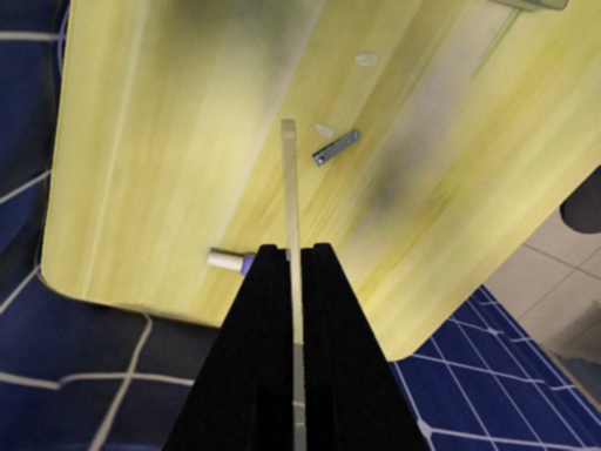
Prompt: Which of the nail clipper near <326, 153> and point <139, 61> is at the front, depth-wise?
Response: It's point <139, 61>.

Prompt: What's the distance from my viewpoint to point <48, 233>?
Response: 35.0 cm or so.

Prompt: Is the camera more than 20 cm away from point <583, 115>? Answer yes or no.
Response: yes

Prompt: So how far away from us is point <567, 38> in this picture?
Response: About 31.3 cm from the camera.

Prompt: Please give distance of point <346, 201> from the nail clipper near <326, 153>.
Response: It comes to 7.4 cm.

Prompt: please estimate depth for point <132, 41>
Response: Point <132, 41> sits about 26.6 cm away.

